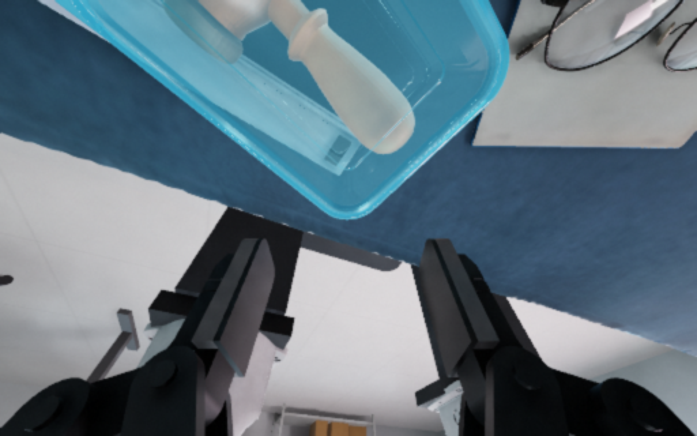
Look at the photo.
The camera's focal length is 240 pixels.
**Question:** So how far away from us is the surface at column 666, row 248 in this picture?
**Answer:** around 0.254m

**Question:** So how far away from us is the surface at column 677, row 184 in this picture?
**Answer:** around 0.206m

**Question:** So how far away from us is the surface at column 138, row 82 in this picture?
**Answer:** around 0.159m

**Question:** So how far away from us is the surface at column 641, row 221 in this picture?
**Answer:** around 0.231m

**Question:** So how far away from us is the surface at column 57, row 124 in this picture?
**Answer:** around 0.175m

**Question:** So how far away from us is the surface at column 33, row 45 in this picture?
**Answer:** around 0.146m

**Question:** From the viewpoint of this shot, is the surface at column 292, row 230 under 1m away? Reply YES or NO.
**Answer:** YES

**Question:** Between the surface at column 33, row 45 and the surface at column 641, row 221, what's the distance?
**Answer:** around 0.486m

